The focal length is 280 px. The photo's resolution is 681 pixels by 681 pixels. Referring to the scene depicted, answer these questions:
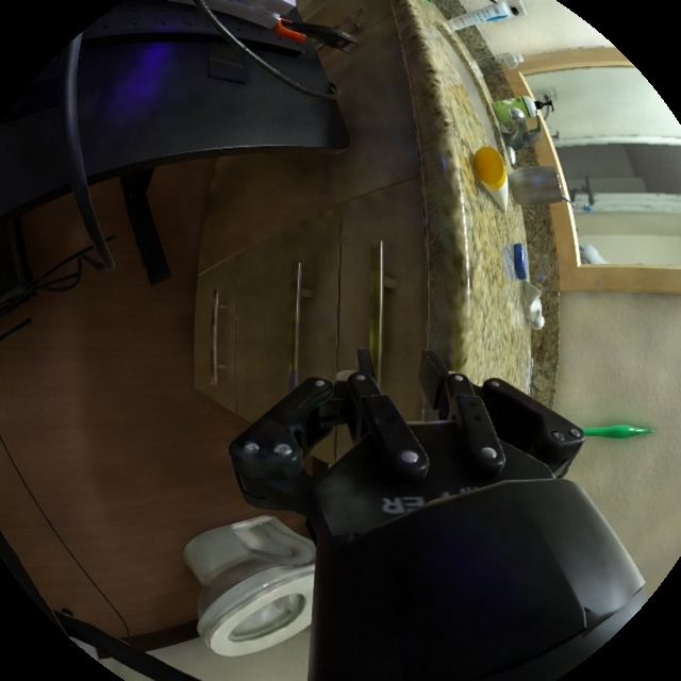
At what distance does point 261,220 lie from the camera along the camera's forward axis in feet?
1.489

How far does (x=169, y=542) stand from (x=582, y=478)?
51.93 inches

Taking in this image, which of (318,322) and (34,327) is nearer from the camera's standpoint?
(318,322)

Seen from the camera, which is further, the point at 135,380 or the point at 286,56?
the point at 135,380

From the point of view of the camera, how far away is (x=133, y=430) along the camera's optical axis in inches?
25.57

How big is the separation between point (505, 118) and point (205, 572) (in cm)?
167.6

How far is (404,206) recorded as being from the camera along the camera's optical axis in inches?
9.93

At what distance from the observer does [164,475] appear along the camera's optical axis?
2.328ft

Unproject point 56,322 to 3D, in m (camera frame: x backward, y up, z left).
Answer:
(-0.477, 0.048, 0.782)

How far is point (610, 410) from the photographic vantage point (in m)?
0.432

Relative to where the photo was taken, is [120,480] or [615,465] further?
[120,480]

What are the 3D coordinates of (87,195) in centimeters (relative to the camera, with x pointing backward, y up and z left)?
(-9.9, 8.6, 15.0)

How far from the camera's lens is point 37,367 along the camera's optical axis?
0.431m

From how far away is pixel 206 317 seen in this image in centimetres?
64.2

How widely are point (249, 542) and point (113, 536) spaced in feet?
1.696

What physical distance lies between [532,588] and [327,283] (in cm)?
33.0

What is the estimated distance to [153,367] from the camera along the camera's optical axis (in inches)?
27.81

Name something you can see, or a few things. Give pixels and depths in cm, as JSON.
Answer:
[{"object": "white tube", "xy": [488, 173], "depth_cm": 21.6}, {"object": "clear bottle", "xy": [491, 67], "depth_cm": 44.2}, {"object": "metal toothbrush cup", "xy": [530, 192], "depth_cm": 40.4}, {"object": "bathroom furniture", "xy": [210, 318], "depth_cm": 62.4}, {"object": "toilet seat", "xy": [253, 604], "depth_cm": 47.2}, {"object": "faucet", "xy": [515, 138], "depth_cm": 48.9}]
